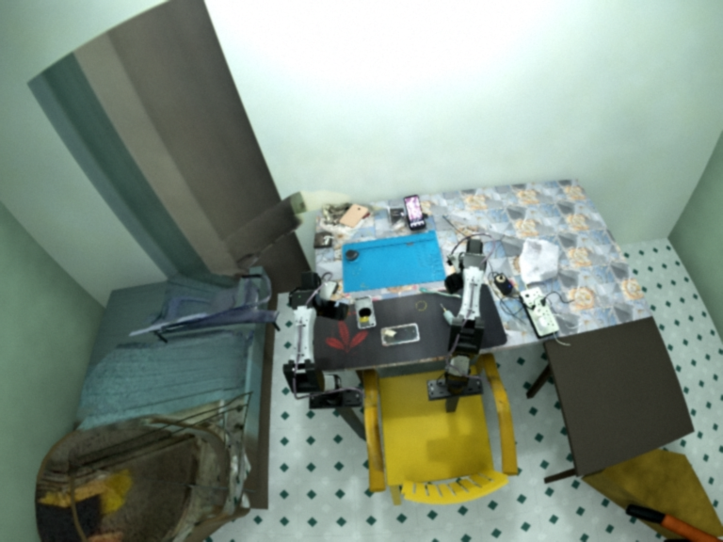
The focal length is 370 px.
quick q: the white plastic bag at pixel <542, 252> under 200 cm from the cam? Reply YES or NO.
YES.
What's the range from the camera to the phone at pixel <414, 209>, in cm? Roughly is fine.
About 177 cm.
The spot at pixel <303, 458> or the spot at pixel <368, 420>: which one is farther away from the camera?
The spot at pixel <303, 458>.
Is it more than 90 cm from the camera to the blue silicone repair mat at pixel <390, 271>? Reply YES or NO.
YES.
Let me know whether the spot at pixel <295, 459> is farther from the camera than 94 cm. Reply YES or NO.
YES.
Farther one, the spot at pixel <662, 368> or the spot at pixel <265, 439>?
The spot at pixel <265, 439>.
Could you estimate how far the spot at pixel <514, 362> is from the camera, in cm? Roughly is fine.
About 205 cm.
